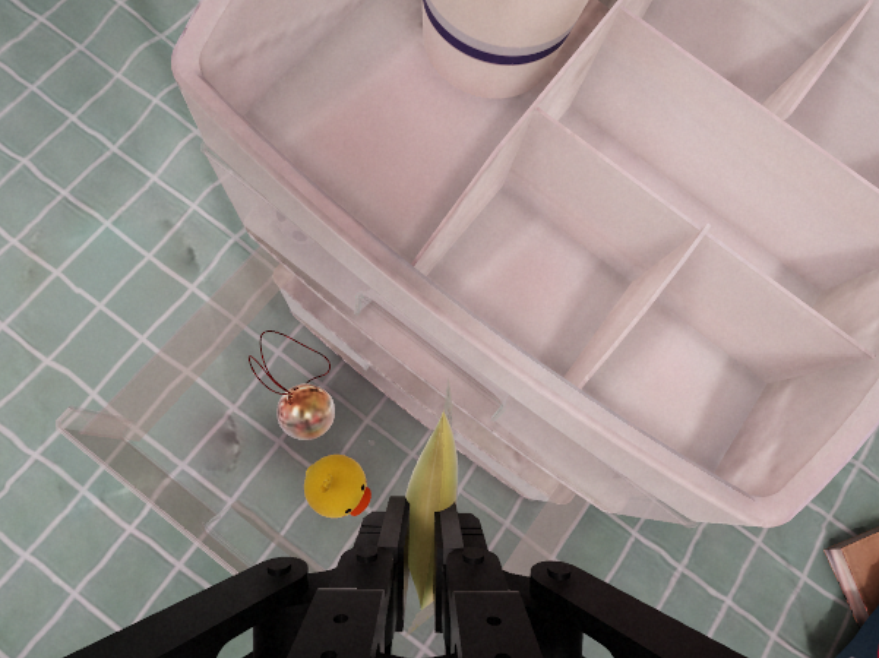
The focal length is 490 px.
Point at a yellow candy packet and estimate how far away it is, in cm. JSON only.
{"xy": [436, 465], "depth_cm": 14.3}
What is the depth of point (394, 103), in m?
0.182
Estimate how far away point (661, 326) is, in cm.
17.4
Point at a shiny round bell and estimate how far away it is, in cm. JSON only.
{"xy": [300, 402], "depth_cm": 24.6}
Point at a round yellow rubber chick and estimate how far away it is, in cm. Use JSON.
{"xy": [345, 493], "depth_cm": 23.7}
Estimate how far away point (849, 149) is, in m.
0.186
